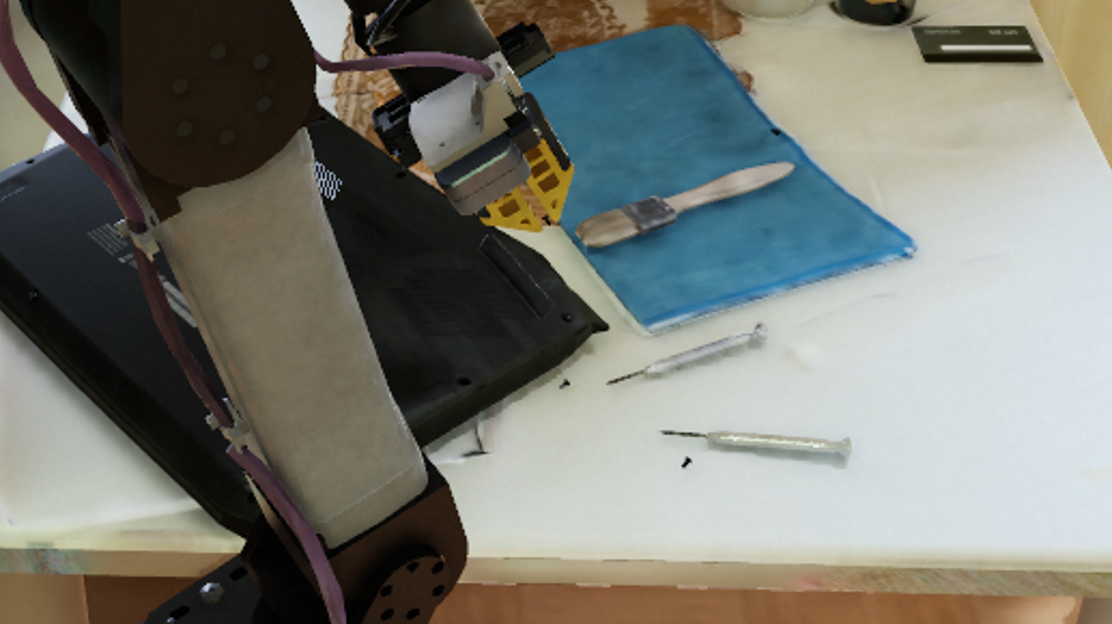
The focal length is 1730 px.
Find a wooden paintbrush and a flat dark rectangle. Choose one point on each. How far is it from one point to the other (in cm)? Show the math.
Wooden paintbrush: pixel (620, 222), depth ≈ 107.9 cm
Flat dark rectangle: pixel (1003, 39), depth ≈ 128.6 cm
Offset in the image plane ≈ 32.9 cm
Depth offset = 128.6 − 107.9 = 20.7 cm
Distance = √(offset in the image plane² + depth offset²) = √(32.9² + 20.7²) = 38.9 cm
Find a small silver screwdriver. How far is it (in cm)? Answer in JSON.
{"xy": [753, 440], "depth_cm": 93.4}
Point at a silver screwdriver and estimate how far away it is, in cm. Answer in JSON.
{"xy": [682, 360], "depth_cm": 98.7}
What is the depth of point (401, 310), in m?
0.994
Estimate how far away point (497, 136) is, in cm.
83.9
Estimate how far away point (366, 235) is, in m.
1.052
